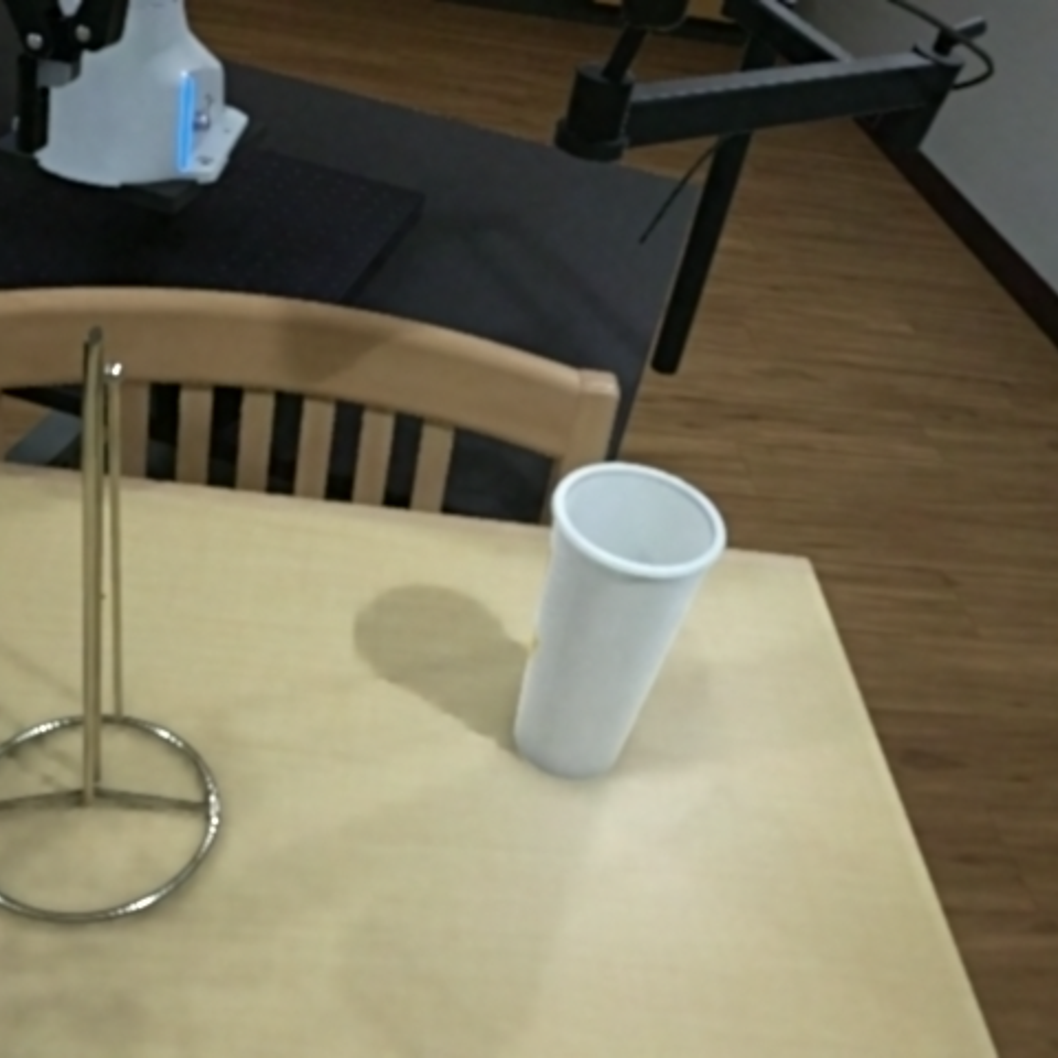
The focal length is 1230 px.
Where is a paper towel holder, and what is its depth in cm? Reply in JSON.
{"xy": [91, 468], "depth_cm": 51.6}
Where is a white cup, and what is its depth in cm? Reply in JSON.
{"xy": [627, 611], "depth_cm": 62.3}
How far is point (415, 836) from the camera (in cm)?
66.8
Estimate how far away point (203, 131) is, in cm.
106.9
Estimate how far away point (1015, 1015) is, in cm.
151.5
